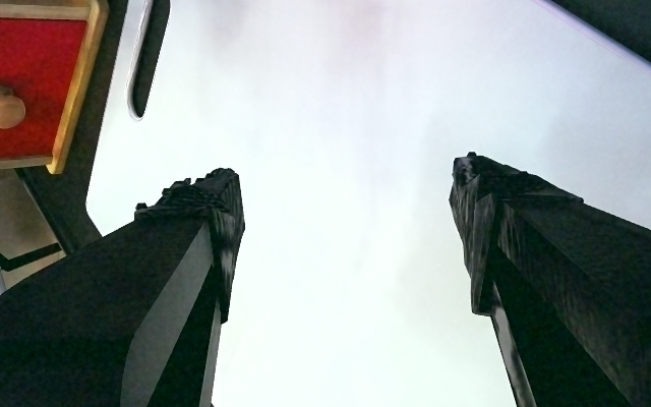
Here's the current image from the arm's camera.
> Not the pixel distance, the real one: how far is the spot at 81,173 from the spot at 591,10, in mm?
Approximately 388 mm.
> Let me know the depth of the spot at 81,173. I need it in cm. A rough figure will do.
Approximately 51 cm.
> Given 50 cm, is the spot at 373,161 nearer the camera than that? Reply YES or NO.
YES.
